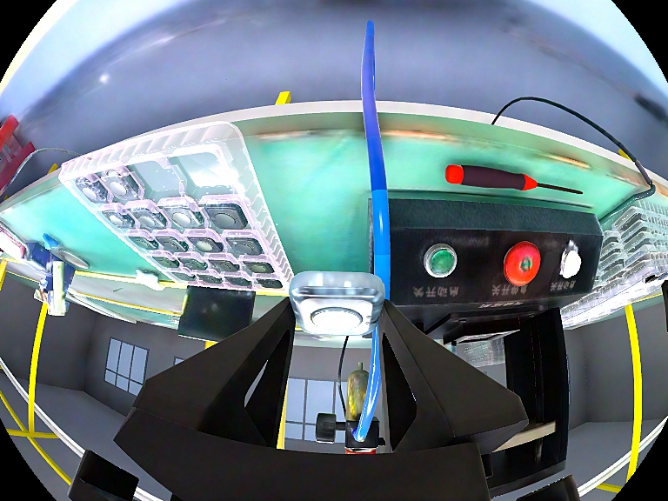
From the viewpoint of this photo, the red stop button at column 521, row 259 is 17.7 centimeters away.
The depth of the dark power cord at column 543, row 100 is 33.3 centimeters.
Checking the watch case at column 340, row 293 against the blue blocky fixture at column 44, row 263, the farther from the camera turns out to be the blue blocky fixture.
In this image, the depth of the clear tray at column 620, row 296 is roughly 23.4 centimeters.
